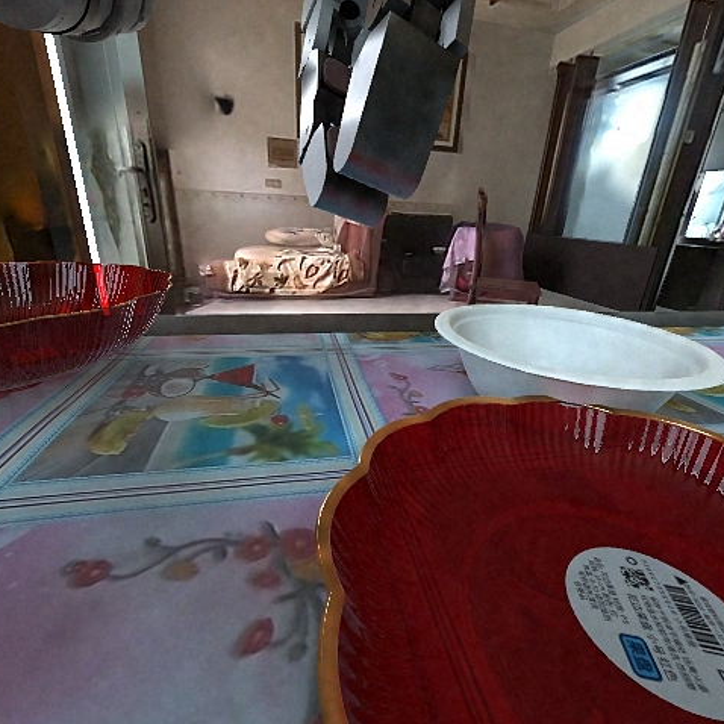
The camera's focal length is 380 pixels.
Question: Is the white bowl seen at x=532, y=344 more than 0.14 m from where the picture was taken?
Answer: yep

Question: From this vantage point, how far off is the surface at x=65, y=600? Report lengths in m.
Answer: 0.101 m

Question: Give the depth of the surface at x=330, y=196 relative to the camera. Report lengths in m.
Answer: 0.173 m

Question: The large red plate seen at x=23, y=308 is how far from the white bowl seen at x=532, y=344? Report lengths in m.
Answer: 0.379 m

